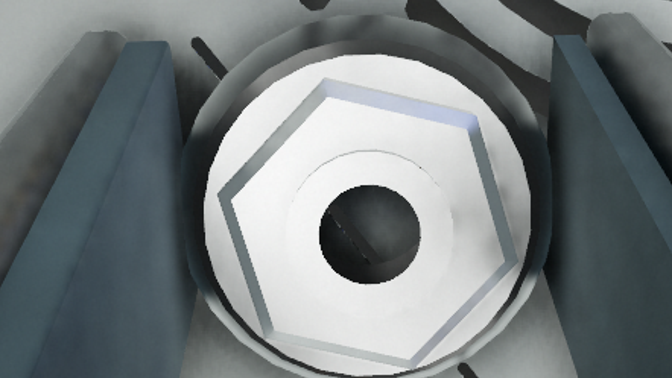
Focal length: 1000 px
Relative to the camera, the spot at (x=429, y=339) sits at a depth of 3 inches.
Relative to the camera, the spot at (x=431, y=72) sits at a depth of 3 inches.
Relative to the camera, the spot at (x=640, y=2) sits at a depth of 3 inches.
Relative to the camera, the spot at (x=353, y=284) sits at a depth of 3 inches.
